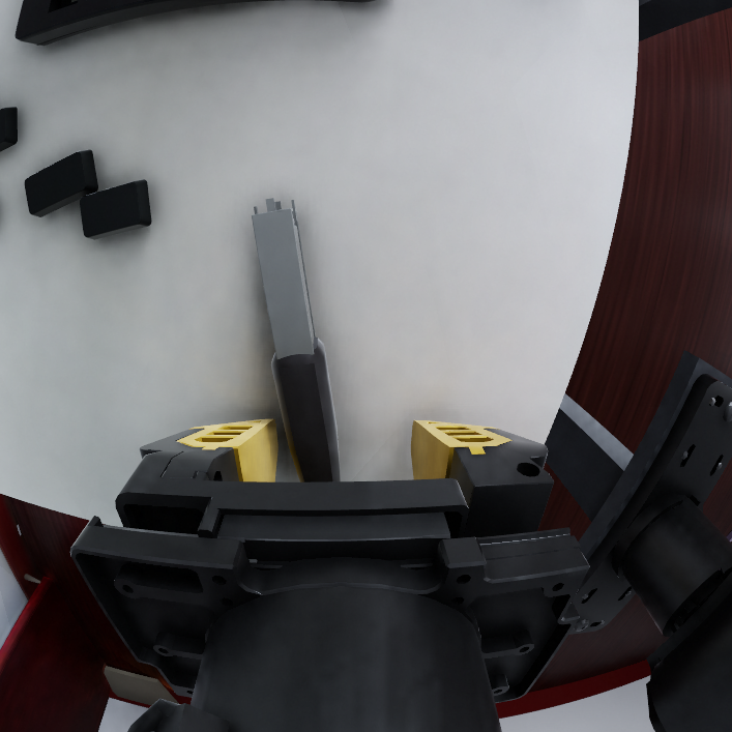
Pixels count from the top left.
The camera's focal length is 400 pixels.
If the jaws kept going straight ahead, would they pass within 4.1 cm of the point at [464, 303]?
No

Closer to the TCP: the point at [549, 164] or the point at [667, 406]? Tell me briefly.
closer: the point at [549, 164]

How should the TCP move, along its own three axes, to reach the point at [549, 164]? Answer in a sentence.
You'd move 7.7 cm right, 11.1 cm up and 0.6 cm forward.

